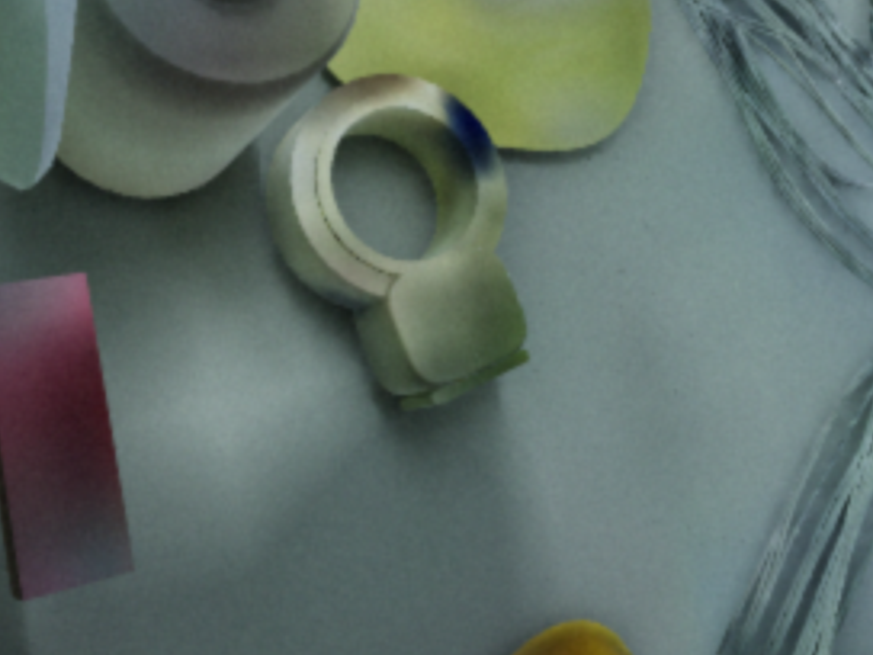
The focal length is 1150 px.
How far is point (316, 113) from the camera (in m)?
0.481
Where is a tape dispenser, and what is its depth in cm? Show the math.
Position in the image: (434, 316)
Endpoints: (333, 90), (480, 385)
Size in pixels = √((480 − 333)² + (385 − 90)²) = 330 px
Physical size ≈ 14.0 cm
Distance = focal length × physical size / size in pixels = 1150 × 14.0 / 330 = 48.8 cm
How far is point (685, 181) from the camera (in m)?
0.611
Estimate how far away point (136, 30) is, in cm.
34.5
